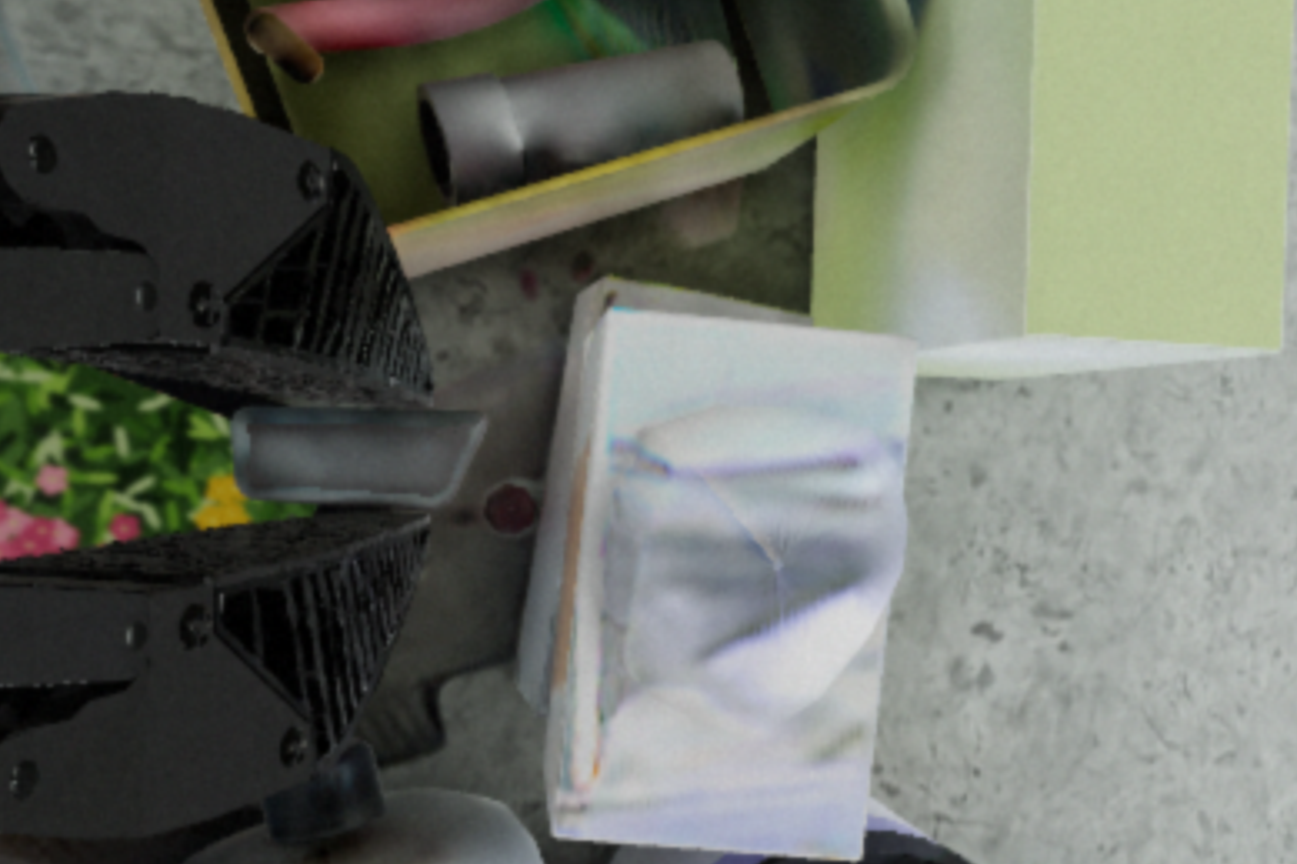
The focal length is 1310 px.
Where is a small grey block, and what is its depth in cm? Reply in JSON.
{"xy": [308, 455], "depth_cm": 19.4}
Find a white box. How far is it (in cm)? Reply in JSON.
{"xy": [741, 645], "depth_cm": 24.6}
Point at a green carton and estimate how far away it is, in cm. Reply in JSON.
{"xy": [1088, 18], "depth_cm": 25.3}
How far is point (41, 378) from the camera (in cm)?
29.9
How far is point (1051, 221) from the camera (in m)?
0.251
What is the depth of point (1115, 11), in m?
0.255
